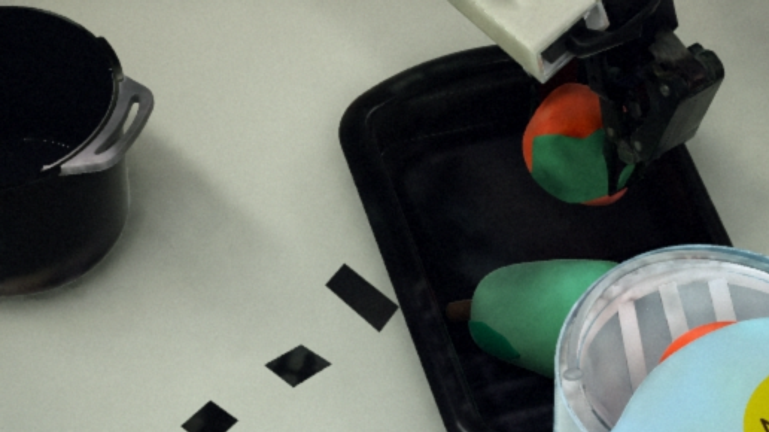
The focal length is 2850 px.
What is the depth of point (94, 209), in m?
1.269
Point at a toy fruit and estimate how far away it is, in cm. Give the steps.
Pixel: (573, 175)
Edge pixels: (550, 94), (585, 204)
Size in the image = √((585 − 550)² + (204 − 94)²) = 115 px
Real size ≈ 5.2 cm
Depth = focal length × real size / size in the image = 2850 × 5.2 / 115 = 128.9 cm
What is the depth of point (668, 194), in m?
1.318
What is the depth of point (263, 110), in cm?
137.5
